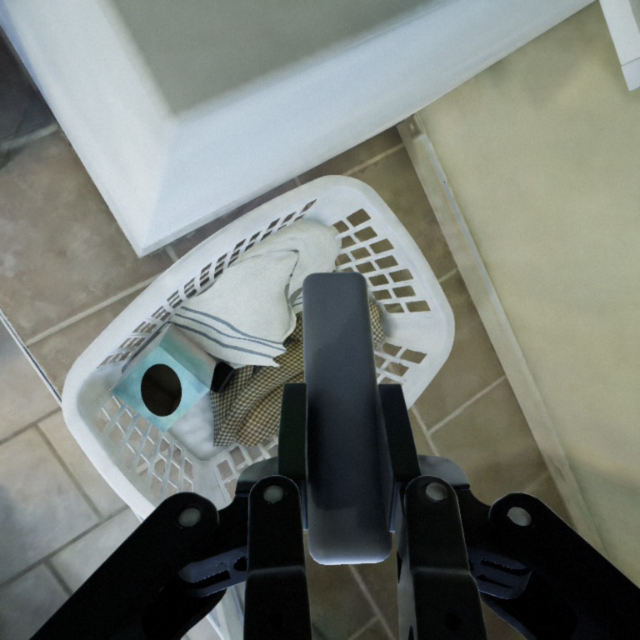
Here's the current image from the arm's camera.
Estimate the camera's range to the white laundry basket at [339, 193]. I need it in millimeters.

827 millimeters

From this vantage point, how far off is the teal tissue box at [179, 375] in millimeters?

823 millimeters

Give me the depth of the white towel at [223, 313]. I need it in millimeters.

891 millimeters

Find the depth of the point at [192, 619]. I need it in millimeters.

111 millimeters

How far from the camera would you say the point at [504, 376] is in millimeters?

1245 millimeters

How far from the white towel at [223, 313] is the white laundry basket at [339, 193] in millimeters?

292 millimeters

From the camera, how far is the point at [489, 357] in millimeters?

1226 millimeters

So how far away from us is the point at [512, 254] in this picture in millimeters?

1011 millimeters

